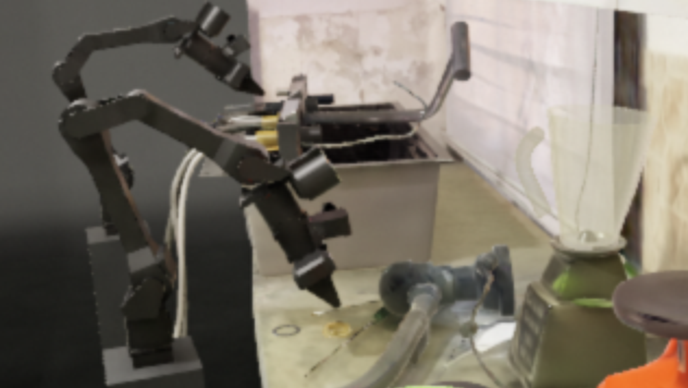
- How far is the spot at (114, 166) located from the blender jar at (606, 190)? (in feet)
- roughly 2.3 feet
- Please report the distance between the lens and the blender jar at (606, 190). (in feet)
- roughly 4.1 feet
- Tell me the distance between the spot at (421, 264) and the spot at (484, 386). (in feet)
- roughly 1.0 feet
